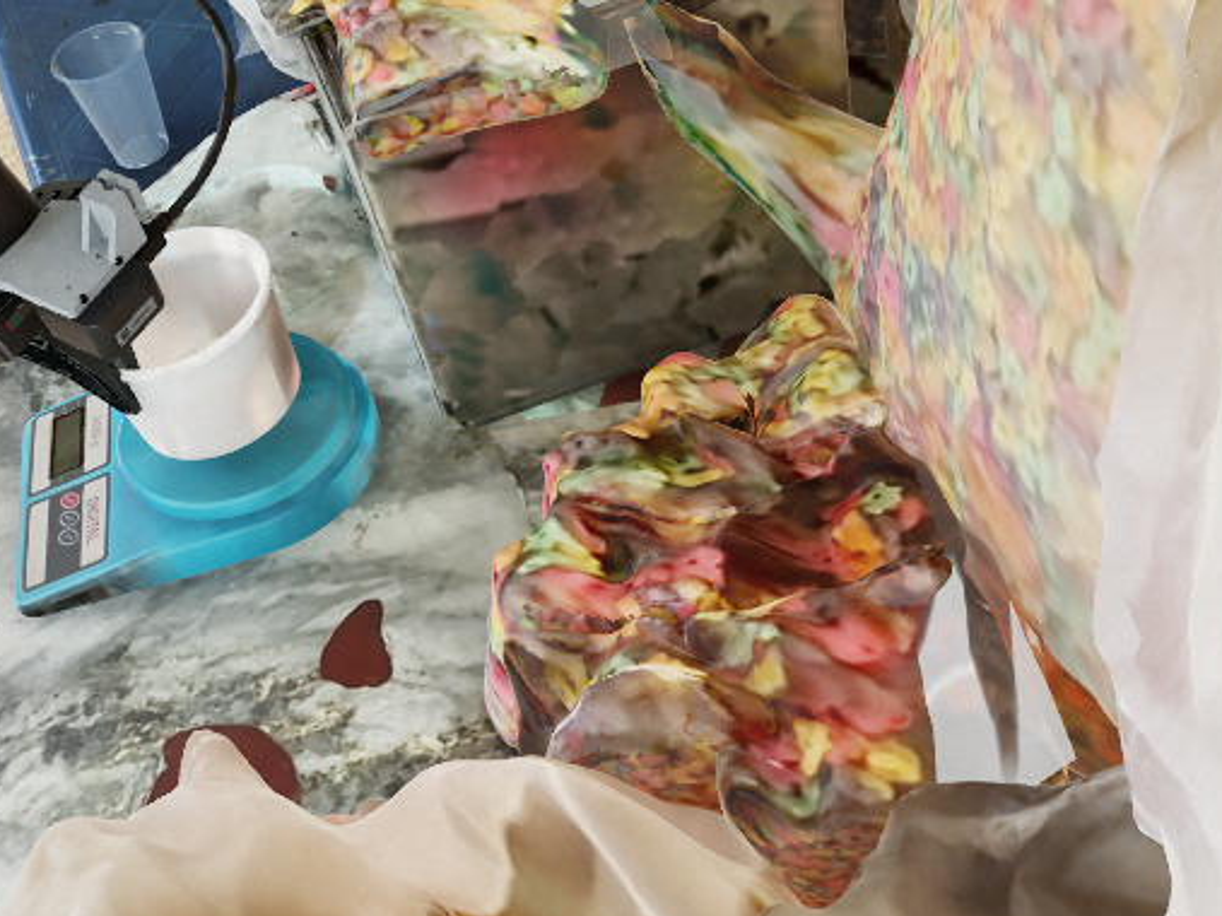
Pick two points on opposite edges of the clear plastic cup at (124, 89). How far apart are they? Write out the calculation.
Physical size ≈ 10.5 cm
Edges: (82, 30), (168, 149)
Size in the image = √((168 - 82)² + (149 - 30)²) = 147 px
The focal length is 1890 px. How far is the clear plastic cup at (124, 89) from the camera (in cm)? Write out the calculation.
Distance = focal length × physical size / size in the image = 1890 × 10.5 / 147 = 135.0 cm
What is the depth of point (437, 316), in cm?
96.1
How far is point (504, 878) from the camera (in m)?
0.637
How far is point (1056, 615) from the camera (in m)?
0.690
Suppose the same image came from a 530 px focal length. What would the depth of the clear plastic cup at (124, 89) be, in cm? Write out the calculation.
Distance = focal length × physical size / size in the image = 530 × 10.5 / 147 = 37.9 cm
